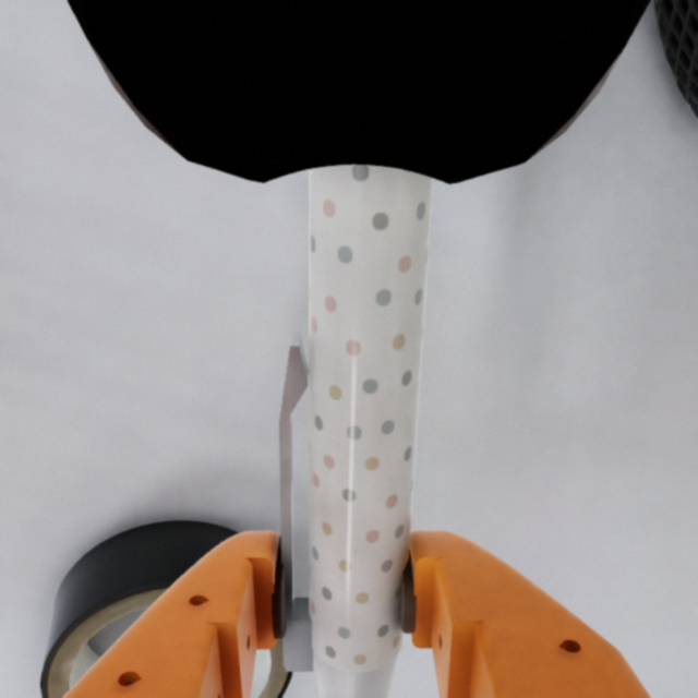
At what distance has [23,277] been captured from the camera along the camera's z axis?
0.118 m

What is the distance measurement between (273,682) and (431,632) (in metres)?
0.083

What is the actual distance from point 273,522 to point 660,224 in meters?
0.098

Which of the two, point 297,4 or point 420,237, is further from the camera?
point 420,237

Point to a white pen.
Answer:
[347, 423]

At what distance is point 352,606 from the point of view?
0.073 m

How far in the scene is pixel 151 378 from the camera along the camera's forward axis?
0.429 feet

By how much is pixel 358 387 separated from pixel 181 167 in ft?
0.221

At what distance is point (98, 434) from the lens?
13.3cm

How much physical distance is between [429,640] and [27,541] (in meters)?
0.095

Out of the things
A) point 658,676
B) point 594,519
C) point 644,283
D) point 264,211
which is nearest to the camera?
point 264,211

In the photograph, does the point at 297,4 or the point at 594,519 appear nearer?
the point at 297,4

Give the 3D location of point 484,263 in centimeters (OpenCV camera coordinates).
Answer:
(2.5, -1.6, 13.7)

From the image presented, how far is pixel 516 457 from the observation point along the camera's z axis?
15.9 centimetres

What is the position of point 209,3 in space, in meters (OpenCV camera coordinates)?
(-0.004, -0.009, 0.018)

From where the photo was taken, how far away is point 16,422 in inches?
5.06

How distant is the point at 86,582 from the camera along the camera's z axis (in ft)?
0.441

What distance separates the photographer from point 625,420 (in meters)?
0.161
